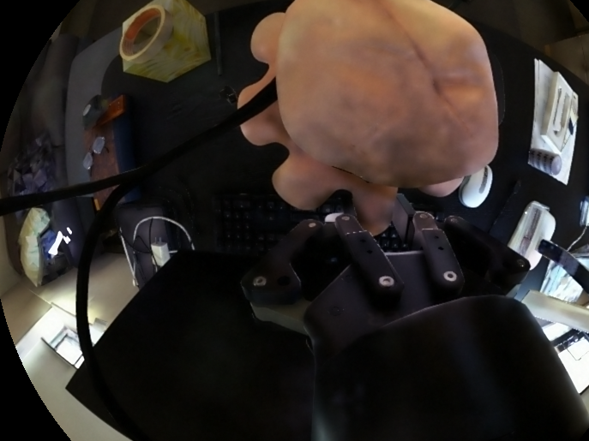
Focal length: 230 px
Operator: Is the gripper currently to the right of the beige tape roll, so that it must move left? Reply YES or NO.
Robot: YES
Operator: Moving forward 300 millimeters along where it's aimed, does the hand stay short of the beige tape roll? Reply YES or NO.
Robot: NO
